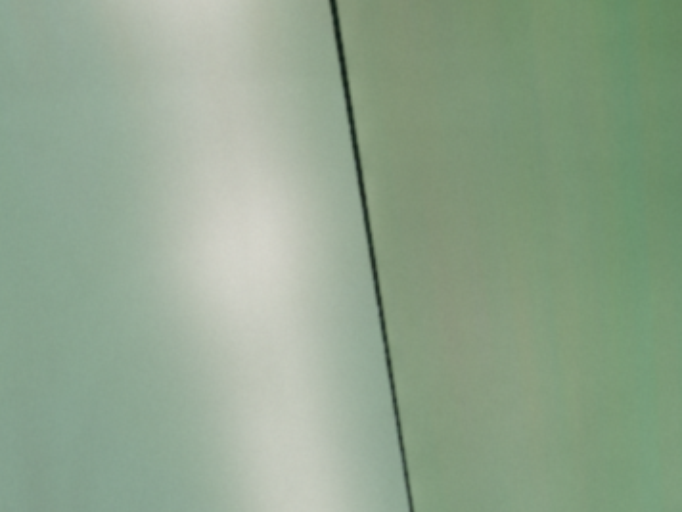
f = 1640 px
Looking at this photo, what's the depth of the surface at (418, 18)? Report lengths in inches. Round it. 6 inches
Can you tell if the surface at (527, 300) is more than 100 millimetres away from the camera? yes
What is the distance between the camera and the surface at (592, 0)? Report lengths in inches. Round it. 6 inches
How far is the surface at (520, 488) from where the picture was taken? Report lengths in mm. 184 millimetres
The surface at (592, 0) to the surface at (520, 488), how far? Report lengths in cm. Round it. 6 centimetres
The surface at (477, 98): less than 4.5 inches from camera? no
